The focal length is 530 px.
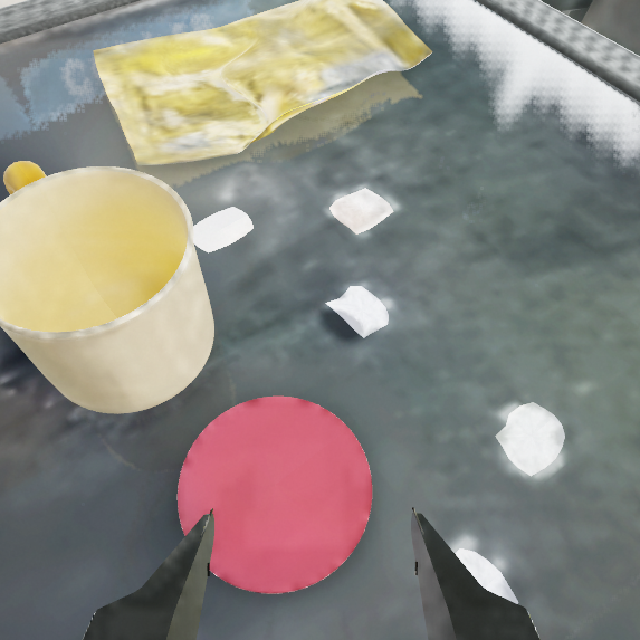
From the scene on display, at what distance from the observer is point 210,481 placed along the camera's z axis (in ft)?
0.809

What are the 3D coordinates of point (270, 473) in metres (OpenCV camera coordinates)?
(-0.023, 0.072, 0.250)

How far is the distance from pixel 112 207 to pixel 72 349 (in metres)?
0.087

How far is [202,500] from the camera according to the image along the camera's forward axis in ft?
0.794

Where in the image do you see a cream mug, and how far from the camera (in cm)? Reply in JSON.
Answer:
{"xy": [41, 274], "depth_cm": 26.5}

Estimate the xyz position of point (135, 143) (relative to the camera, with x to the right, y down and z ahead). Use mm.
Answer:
(-127, -121, 364)

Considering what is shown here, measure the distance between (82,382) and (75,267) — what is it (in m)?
0.080

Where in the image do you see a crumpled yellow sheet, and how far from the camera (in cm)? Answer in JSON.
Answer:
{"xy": [179, 87], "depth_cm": 40.8}

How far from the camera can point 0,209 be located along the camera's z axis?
230 mm

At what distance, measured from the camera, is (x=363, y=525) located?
0.238 metres

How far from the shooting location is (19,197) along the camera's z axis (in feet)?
0.772

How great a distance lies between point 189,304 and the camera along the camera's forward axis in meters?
0.234

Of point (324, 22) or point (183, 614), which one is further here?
point (324, 22)

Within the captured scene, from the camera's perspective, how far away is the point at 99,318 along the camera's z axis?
29.2cm

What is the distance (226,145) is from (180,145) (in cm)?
3.1

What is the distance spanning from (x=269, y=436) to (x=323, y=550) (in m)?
0.058

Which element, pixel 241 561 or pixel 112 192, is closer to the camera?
pixel 241 561

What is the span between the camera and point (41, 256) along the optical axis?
260 mm

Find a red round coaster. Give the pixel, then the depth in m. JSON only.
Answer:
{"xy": [269, 538], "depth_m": 0.234}
